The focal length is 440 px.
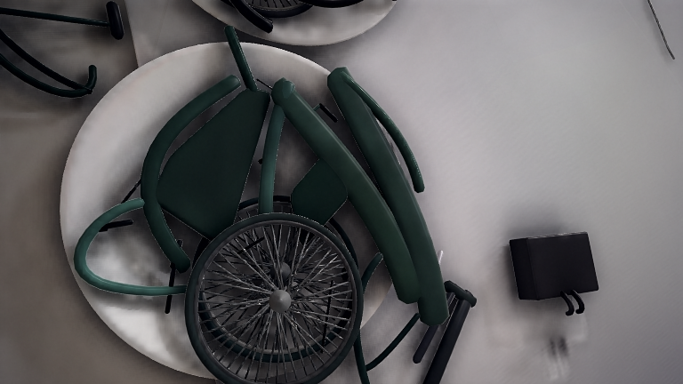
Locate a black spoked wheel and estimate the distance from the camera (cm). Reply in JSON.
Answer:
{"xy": [282, 298], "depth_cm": 16.4}

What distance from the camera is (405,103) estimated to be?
227mm

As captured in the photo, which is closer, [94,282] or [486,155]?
[94,282]

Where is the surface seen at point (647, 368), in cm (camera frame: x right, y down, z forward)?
(17.1, 9.8, 24.8)

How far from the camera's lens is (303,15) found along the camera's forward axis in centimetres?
20.8

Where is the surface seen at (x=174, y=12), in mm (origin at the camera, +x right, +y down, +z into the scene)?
(-73, -79, 195)

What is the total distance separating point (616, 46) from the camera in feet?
0.960

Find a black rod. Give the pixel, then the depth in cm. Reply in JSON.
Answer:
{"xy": [437, 365], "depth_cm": 19.9}

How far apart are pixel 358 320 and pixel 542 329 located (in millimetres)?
114

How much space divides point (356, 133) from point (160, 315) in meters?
0.105

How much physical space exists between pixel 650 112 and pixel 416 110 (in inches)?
6.92

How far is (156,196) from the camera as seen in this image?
0.524 feet

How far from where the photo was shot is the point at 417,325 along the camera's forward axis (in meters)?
0.205

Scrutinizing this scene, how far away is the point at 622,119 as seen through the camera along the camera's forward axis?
0.280 m

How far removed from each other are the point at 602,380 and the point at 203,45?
0.845 ft

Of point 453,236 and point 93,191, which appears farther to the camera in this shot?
point 453,236

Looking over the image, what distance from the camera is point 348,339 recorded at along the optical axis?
0.557 ft

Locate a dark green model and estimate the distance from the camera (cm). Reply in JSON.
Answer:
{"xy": [221, 161], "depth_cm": 17.3}

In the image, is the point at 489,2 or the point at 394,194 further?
the point at 489,2

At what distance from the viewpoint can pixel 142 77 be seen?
0.560 feet
